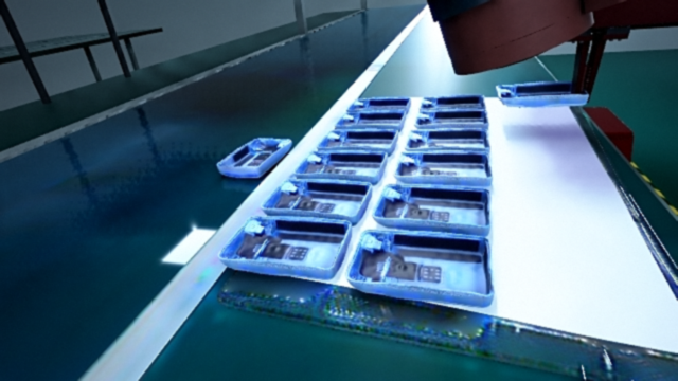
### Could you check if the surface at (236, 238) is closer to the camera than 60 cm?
Yes

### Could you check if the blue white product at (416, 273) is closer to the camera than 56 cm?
Yes

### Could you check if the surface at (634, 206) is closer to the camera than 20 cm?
No

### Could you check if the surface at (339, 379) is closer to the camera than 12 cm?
No

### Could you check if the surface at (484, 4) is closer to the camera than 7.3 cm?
No

